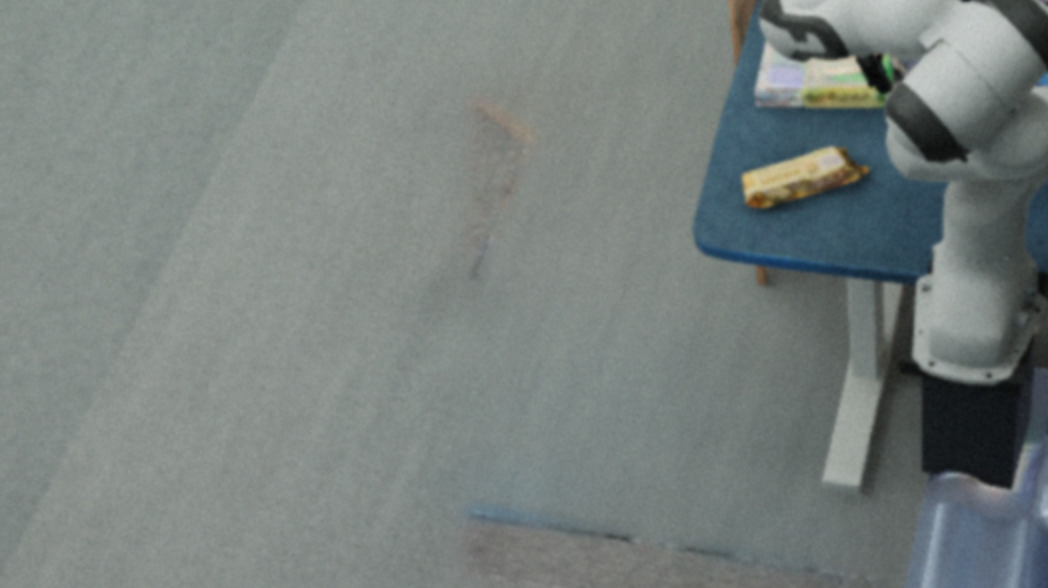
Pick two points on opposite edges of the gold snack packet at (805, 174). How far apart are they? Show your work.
Real span ~ 17.6 cm
Endpoints: (746, 194), (853, 160)
Span in pixels = sqrt((853 - 746)**2 + (194 - 160)**2) = 112 px
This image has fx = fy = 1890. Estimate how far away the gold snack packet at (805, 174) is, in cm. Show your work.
Depth = focal length * real span / span in pixels = 1890 * 17.6 / 112 = 297.0 cm
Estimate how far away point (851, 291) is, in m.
3.329
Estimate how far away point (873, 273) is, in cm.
277.4
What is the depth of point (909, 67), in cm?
298.5
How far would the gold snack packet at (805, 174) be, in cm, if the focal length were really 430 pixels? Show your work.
Depth = focal length * real span / span in pixels = 430 * 17.6 / 112 = 67.6 cm
